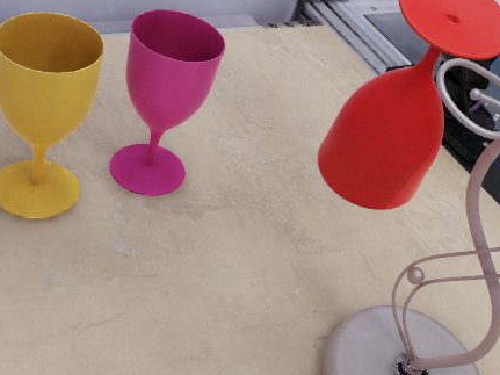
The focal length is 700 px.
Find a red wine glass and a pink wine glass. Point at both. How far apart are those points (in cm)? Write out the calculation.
Red wine glass: pixel (389, 170), depth ~ 49.6 cm
Pink wine glass: pixel (183, 73), depth ~ 60.7 cm
Gap in the image plane ~ 18.8 cm
Depth gap = 60.7 - 49.6 = 11.1 cm
Distance = sqrt(gap in the image plane**2 + depth gap**2) = sqrt(18.8**2 + 11.1**2) = 21.8 cm
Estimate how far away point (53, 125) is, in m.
0.57
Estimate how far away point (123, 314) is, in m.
0.59
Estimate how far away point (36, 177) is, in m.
0.64
